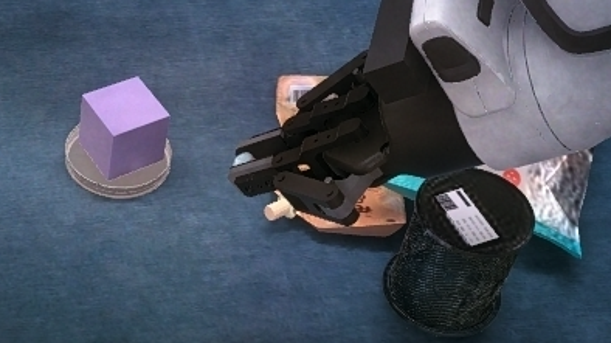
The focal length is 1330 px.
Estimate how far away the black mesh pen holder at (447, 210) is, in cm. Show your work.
Real size ≈ 12.5 cm
Edges: (423, 332), (492, 172)
Size in pixels = sqrt((492 - 423)^2 + (332 - 172)^2) = 174 px
Distance = focal length * real size / size in pixels = 1330 * 12.5 / 174 = 95.5 cm
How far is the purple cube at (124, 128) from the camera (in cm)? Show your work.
Real size ≈ 6.9 cm
Edges: (108, 86), (140, 169)
Size in pixels = sqrt((140 - 108)^2 + (169 - 86)^2) = 89 px
Distance = focal length * real size / size in pixels = 1330 * 6.9 / 89 = 103.1 cm
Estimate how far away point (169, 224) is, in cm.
102.4
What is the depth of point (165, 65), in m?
1.14
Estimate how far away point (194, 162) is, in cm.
107.0
